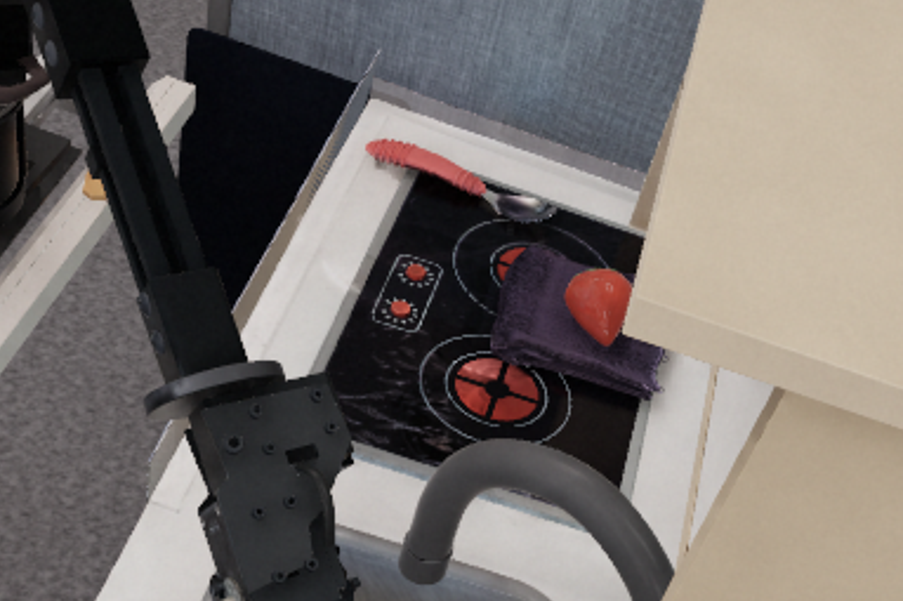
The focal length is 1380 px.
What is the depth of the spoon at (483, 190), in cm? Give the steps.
Actual span ≈ 12.8 cm
Edge pixels: (371, 141), (546, 218)
Span in the image = sqrt((546 - 371)^2 + (218 - 141)^2) = 191 px
Distance = focal length * actual span / span in the image = 1380 * 12.8 / 191 = 92.5 cm
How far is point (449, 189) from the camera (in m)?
0.925
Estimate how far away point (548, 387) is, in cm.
83.3
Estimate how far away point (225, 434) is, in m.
0.472
